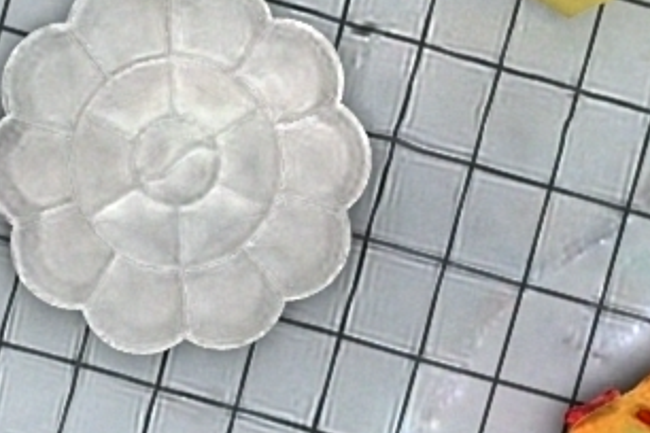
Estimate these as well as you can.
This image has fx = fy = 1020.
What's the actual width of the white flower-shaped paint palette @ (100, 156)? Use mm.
179 mm.
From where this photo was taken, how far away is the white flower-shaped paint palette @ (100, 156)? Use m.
0.47 m.
